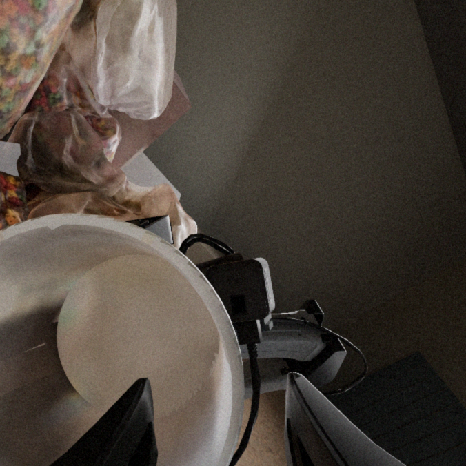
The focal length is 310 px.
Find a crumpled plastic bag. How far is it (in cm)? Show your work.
Position in the image: (45, 166)
Edges: (16, 167), (104, 145)
Span in the image = sqrt((104 - 16)^2 + (167 - 145)^2) = 91 px
Real span: about 20.2 cm
Depth = focal length * real span / span in the image = 310 * 20.2 / 91 = 68.8 cm
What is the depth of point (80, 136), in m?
0.74
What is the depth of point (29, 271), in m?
0.12
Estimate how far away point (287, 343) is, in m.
0.42
